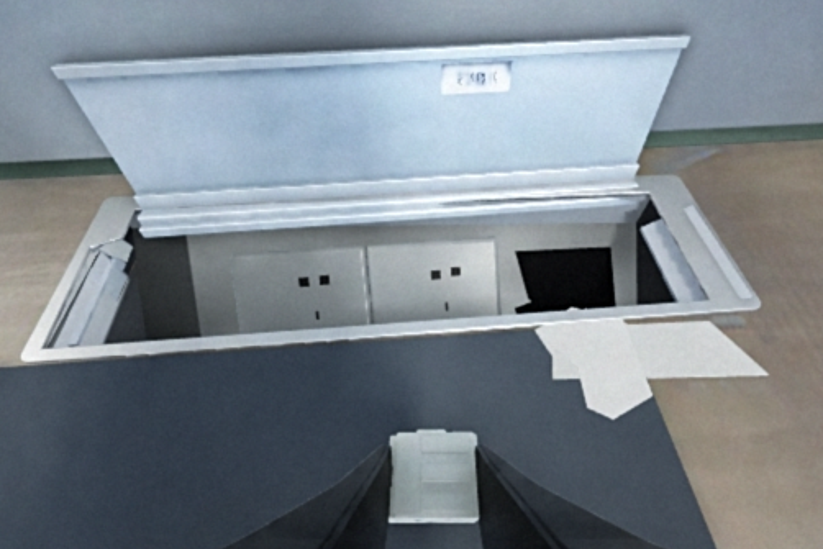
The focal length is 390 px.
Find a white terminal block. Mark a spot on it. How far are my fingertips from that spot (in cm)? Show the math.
Where the fingertips would meet: at (429, 456), depth: about 11.3 cm
White terminal block: at (430, 459), depth: about 11.0 cm
Ahead = object depth - fingertip depth = 11.0 - 11.3 = -0.3 cm
Right of the fingertips: about 0.0 cm
Down from the fingertips: about 0.0 cm
Distance = sqrt(ahead^2 + right^2 + down^2) = sqrt((-0.3)^2 + 0.0^2 + 0.0^2) = 0.3 cm
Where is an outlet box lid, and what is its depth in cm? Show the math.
Position in the image: (495, 94)
Edge pixels: (108, 150), (652, 124)
Size in pixels = sqrt((652 - 108)^2 + (150 - 124)^2) = 545 px
Real size: about 30.6 cm
Depth = focal length * real size / size in pixels = 390 * 30.6 / 545 = 21.9 cm
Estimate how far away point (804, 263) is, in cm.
21.5
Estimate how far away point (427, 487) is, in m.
0.106
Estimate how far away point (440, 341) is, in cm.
18.9
